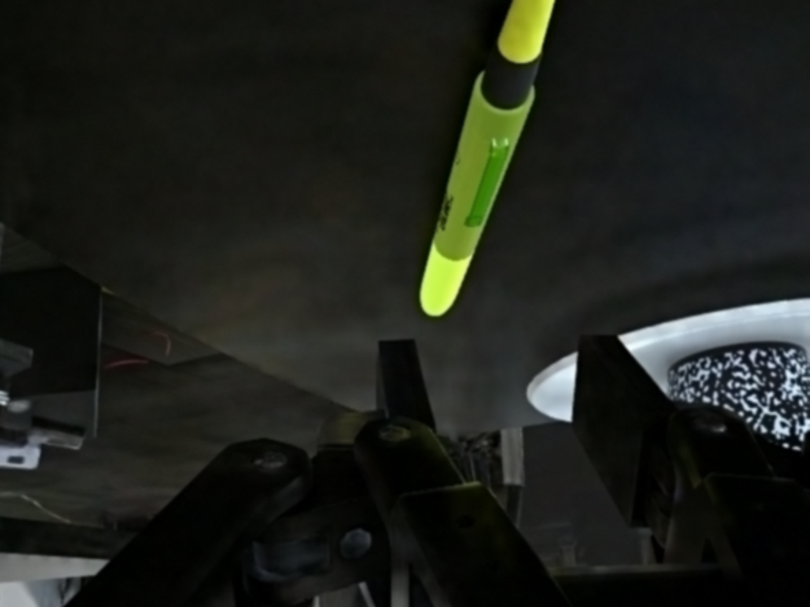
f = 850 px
### How far would the fingers have to move in a straight line to touch the yellow-green marker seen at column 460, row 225? I need it in cm.
6.3 centimetres

### Does the TCP fall short of point column 67, row 249 after 6 centimetres along its heading? (Y/N)
Y

### What's the move from fingertips to point column 553, row 15, per gripper axis? I need it in cm.
1.2 centimetres to the right; 6.8 centimetres up; 2.0 centimetres forward

